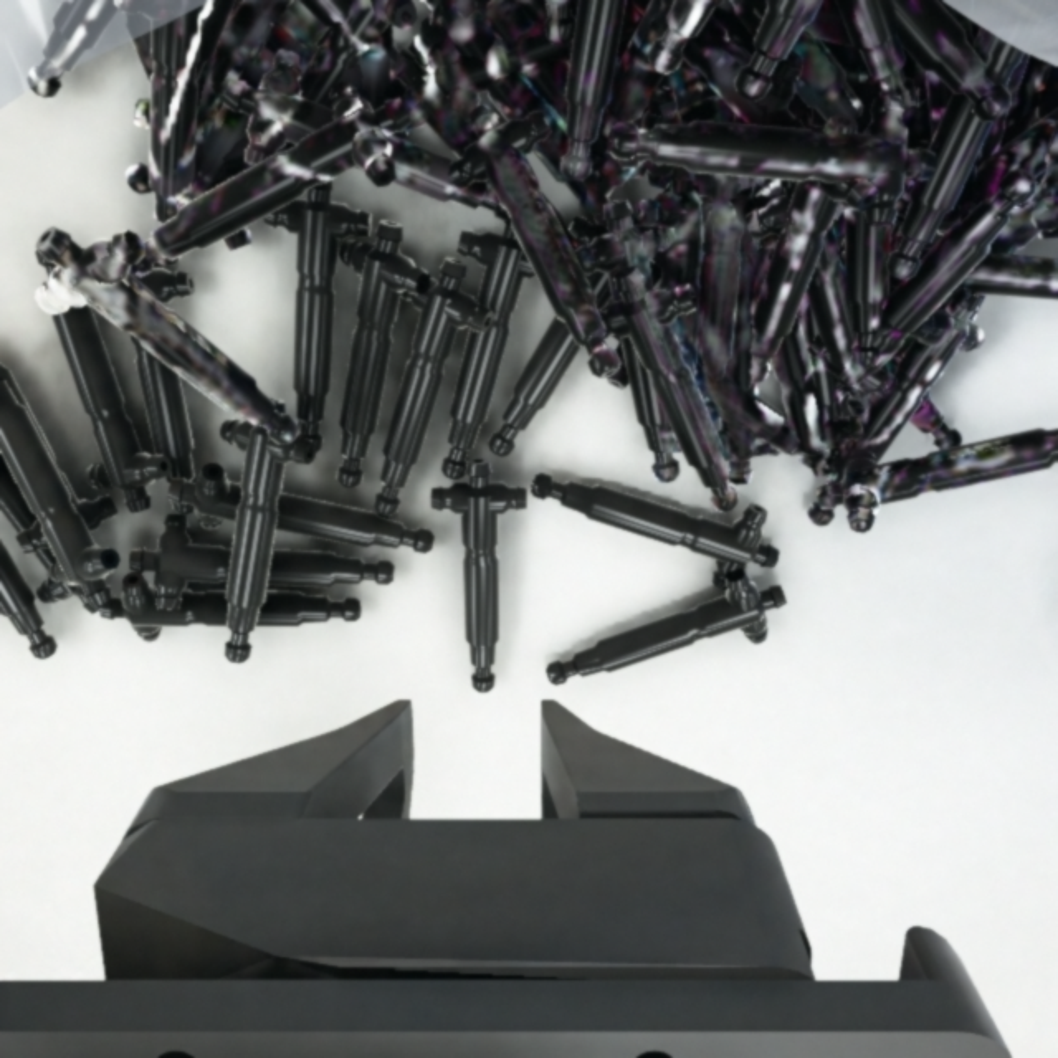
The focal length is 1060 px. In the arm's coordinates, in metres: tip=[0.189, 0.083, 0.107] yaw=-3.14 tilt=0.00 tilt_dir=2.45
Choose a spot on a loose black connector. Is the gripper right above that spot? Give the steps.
Loose black connector: pixel (478, 524)
Going straight down, the gripper lands at: (486, 618)
Error right in the image ≈ -0.001 m
Error up in the image ≈ 0.024 m
Image right, in the arm's axes = (cos(yaw), sin(yaw)) = (cos(-3.14), sin(-3.14)) = (-1.000, -0.002)
Image up, in the arm's axes = (-sin(yaw), cos(yaw)) = (0.002, -1.000)
Move = error right × image right + error up × image up = -0.001 × (-1.000, -0.002) + 0.024 × (0.002, -1.000) = (0.001, -0.024) m
Goal = tip + move = (0.189, 0.083) + (0.001, -0.024) = (0.190, 0.059) m
Length of the move = √(0.001² + (-0.024)²) = 0.024 m
Lined up (within 0.02 m)? 0.024 ≥ 0.02, so no
